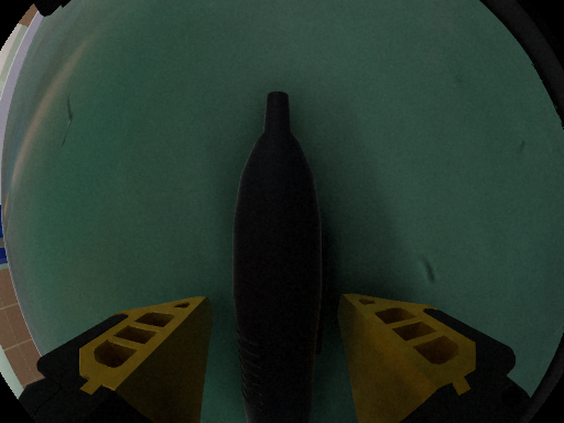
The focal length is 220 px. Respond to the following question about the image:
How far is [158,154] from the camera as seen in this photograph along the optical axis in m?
0.108

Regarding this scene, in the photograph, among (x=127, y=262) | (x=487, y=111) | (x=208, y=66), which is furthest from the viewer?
(x=127, y=262)

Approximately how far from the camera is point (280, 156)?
6.6cm

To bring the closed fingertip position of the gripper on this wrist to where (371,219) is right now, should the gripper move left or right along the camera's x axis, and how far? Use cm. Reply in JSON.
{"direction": "right", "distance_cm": 3.9}

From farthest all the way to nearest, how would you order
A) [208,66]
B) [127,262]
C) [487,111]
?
[127,262] > [208,66] > [487,111]

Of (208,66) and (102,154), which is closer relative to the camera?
(208,66)

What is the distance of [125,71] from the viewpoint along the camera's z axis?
11.6 centimetres

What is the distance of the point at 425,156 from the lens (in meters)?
0.077

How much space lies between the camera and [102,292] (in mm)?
133

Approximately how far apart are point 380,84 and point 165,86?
11.6cm

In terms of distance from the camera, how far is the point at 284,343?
63 millimetres

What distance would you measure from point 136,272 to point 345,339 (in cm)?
12.7

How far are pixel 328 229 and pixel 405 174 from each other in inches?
1.55

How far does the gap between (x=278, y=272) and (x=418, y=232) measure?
0.060 meters

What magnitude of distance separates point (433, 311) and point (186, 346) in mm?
81

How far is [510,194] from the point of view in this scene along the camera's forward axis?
66 mm

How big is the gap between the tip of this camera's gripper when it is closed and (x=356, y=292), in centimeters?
3.6

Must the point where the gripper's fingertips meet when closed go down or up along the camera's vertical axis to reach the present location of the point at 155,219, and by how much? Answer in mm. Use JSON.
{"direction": "up", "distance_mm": 35}

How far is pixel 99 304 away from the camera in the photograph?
0.450 ft

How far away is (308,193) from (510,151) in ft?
0.345

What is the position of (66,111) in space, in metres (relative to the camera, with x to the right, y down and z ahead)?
(-0.235, -0.109, 0.144)

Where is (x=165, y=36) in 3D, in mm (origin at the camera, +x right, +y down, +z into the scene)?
(-80, -120, 106)

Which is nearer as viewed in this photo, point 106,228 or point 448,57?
point 448,57

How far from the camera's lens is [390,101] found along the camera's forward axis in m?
0.079

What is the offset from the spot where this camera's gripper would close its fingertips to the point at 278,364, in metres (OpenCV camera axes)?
(0.002, 0.012, -0.023)

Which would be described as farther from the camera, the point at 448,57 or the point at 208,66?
the point at 208,66

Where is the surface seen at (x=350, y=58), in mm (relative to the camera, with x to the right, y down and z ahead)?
(31, -69, 82)
